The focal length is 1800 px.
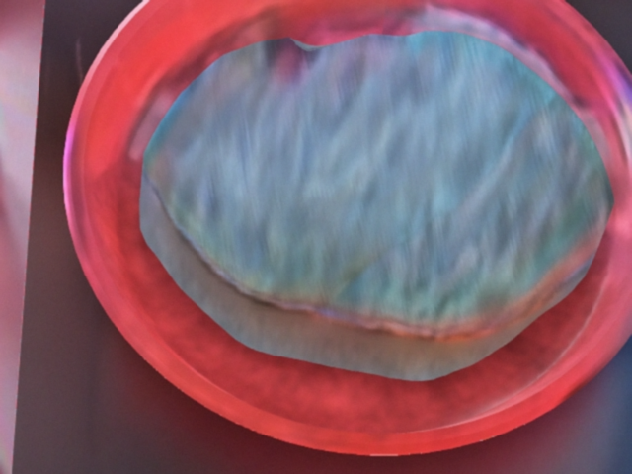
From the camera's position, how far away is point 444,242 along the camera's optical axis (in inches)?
28.73

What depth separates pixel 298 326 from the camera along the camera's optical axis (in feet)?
2.352

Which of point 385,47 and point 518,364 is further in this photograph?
point 385,47

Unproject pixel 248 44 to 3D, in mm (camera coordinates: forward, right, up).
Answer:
(776, -29, 83)

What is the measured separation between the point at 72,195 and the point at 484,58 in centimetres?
19.2

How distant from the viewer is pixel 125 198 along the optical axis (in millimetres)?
739

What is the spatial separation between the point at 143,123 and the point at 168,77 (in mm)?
23

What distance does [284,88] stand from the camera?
0.767 metres

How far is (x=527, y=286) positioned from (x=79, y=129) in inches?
7.48

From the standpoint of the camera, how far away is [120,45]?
0.734 m

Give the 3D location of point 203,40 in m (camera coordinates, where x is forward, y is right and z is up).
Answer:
(0.766, -0.048, 0.083)

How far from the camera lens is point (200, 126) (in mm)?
756

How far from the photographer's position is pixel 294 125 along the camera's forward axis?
75.8 cm

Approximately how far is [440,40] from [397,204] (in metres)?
0.085

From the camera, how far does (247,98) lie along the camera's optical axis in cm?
76.3

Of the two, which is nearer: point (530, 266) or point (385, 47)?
point (530, 266)

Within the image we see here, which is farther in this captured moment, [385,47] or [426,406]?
[385,47]

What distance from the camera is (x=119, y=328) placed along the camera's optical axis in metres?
0.683

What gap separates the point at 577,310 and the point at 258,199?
0.451ft

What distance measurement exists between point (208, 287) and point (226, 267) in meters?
0.011

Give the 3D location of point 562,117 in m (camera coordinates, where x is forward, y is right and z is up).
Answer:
(0.764, 0.104, 0.051)
